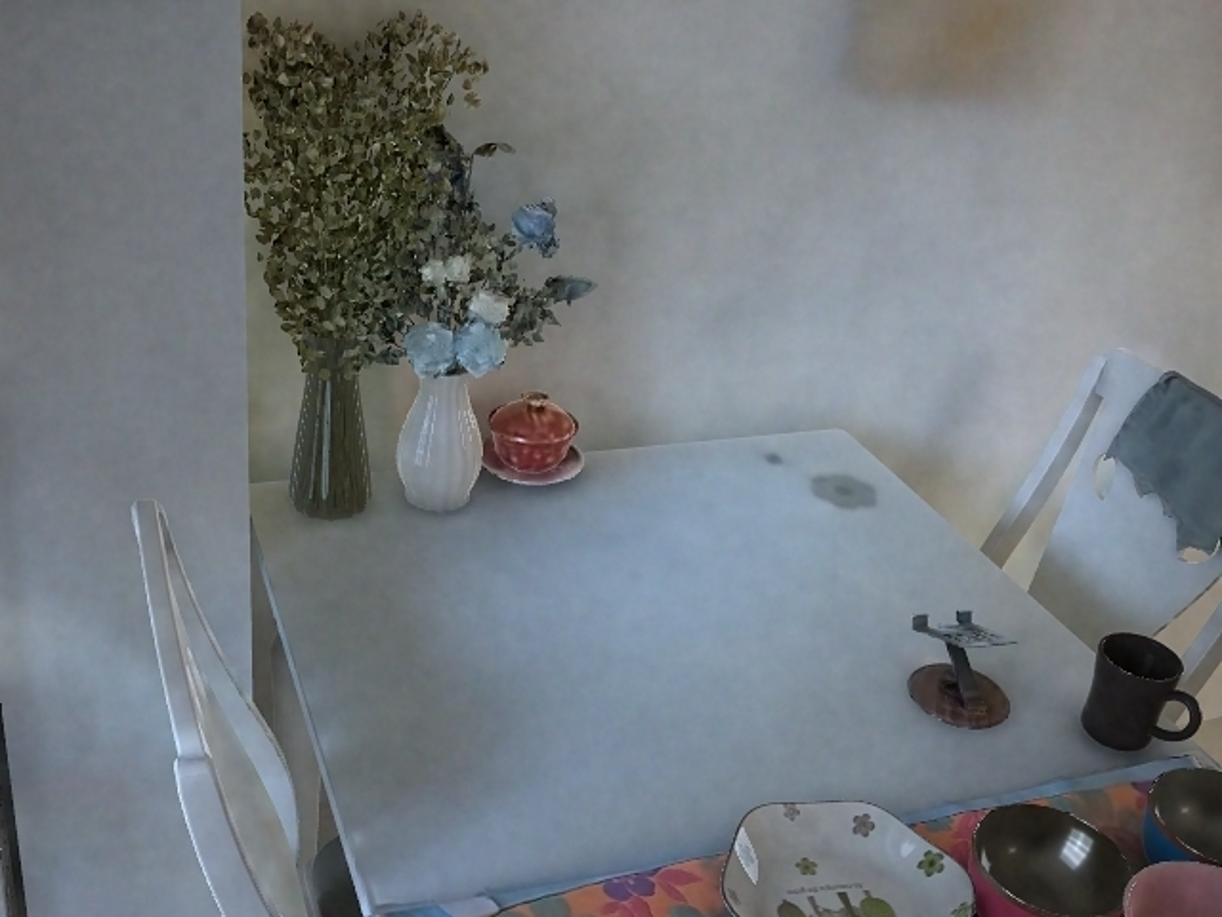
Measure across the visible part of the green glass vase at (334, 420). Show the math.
Real span ≈ 7.1 cm
Opposite edges: (297, 420), (364, 420)
Span in the image = 364 - 297 = 67 px
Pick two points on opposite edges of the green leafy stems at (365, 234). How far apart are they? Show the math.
Real span ≈ 33.2 cm
Opposite edges: (365, 40), (365, 368)
Span in the image = 368 - 40 = 328 px
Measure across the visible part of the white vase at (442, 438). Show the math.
Real span ≈ 9.0 cm
Opposite edges: (399, 438), (480, 438)
Span in the image = 480 - 399 = 81 px
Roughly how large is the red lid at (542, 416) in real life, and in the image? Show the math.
Real span ≈ 9.2 cm
Opposite edges: (492, 416), (570, 416)
Span in the image = 570 - 492 = 78 px
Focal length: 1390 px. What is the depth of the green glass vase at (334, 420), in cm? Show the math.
Depth = focal length * real span / span in the image = 1390 * 7.1 / 67 = 147.3 cm
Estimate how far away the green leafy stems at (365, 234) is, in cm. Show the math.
Depth = focal length * real span / span in the image = 1390 * 33.2 / 328 = 140.7 cm
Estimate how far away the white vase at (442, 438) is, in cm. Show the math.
Depth = focal length * real span / span in the image = 1390 * 9.0 / 81 = 154.4 cm
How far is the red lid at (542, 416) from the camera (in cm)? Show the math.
Depth = focal length * real span / span in the image = 1390 * 9.2 / 78 = 163.9 cm
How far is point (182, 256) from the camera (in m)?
1.250
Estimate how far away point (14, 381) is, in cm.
124.8
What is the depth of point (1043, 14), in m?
1.742
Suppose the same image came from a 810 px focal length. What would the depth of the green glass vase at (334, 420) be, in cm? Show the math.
Depth = focal length * real span / span in the image = 810 * 7.1 / 67 = 85.8 cm
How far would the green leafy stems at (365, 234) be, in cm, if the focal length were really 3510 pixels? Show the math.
Depth = focal length * real span / span in the image = 3510 * 33.2 / 328 = 355.3 cm
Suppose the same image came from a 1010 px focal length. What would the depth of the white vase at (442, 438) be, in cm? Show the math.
Depth = focal length * real span / span in the image = 1010 * 9.0 / 81 = 112.2 cm
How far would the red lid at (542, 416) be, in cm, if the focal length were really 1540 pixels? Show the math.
Depth = focal length * real span / span in the image = 1540 * 9.2 / 78 = 181.6 cm
